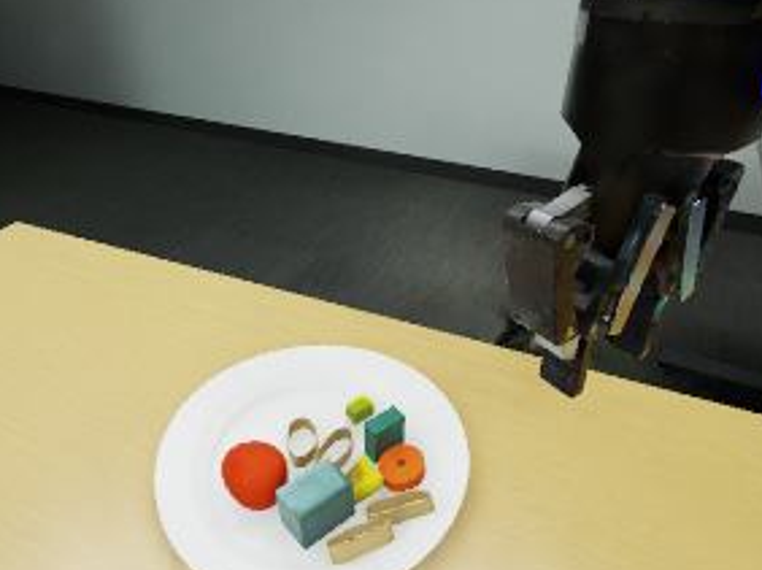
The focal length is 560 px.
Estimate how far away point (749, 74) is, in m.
0.186
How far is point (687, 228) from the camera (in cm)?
25.1
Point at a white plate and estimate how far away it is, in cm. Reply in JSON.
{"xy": [201, 425], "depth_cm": 43.2}
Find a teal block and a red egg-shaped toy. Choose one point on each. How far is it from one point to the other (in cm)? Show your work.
Teal block: pixel (312, 498), depth ≈ 35.6 cm
Red egg-shaped toy: pixel (258, 471), depth ≈ 36.6 cm
Offset in the image plane ≈ 3.9 cm
Depth offset = 36.6 - 35.6 = 1.0 cm
Straight-line distance = sqrt(offset in the image plane^2 + depth offset^2) = sqrt(3.9^2 + 1.0^2) = 4.0 cm
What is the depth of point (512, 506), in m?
0.393
